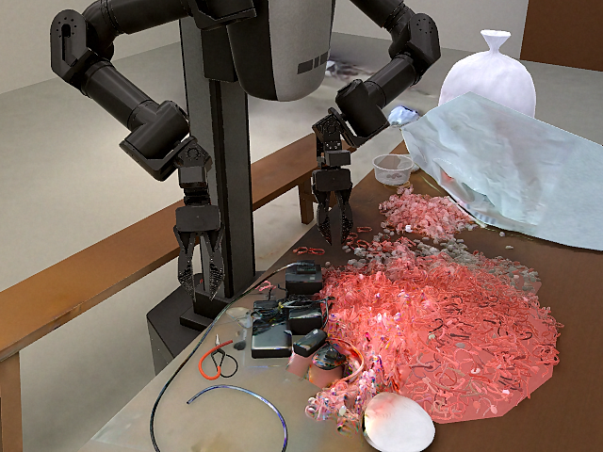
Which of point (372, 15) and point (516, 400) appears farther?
point (372, 15)

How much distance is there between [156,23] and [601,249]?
1110 mm

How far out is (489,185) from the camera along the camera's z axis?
67.09 inches

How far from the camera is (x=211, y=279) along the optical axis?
1.20m

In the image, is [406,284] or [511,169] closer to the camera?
[406,284]

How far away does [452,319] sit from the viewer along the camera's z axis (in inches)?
48.39

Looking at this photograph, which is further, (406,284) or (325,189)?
(325,189)

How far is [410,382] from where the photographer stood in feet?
3.74

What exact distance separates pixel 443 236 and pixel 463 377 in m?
0.52

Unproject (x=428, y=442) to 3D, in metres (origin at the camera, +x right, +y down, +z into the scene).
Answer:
(0.197, 0.335, 1.025)

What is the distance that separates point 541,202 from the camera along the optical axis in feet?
5.49

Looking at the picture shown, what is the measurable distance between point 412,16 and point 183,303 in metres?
1.08

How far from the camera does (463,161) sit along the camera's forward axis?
5.700ft

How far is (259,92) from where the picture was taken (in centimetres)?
148.6

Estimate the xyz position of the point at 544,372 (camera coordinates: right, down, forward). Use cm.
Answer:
(43.3, 26.1, 117.8)

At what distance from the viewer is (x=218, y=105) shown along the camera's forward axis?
161.5 cm

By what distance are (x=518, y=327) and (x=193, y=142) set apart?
0.70 metres

